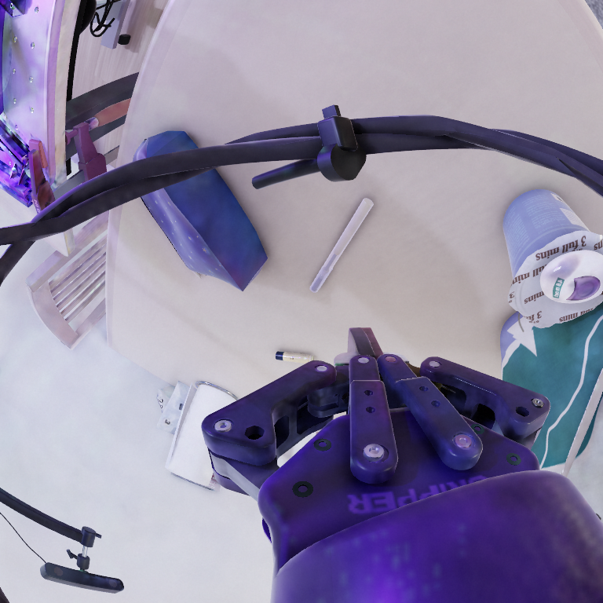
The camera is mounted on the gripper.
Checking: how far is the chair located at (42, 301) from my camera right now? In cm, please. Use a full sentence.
The camera sees the chair located at (42, 301) at a depth of 56.9 centimeters.
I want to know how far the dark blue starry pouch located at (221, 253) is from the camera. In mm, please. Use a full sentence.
The distance from the camera to the dark blue starry pouch located at (221, 253) is 281 millimeters.
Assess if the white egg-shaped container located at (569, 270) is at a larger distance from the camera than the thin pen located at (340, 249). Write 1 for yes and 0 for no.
0
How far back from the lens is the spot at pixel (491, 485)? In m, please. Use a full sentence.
The spot at pixel (491, 485) appears at a camera distance of 0.032 meters.
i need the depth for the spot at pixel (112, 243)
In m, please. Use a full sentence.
Along the camera's viewing axis, the spot at pixel (112, 243) is 0.413 meters out.
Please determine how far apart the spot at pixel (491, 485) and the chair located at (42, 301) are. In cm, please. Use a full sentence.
distance from the spot at pixel (491, 485) to the chair located at (42, 301) is roughly 89.6 centimeters
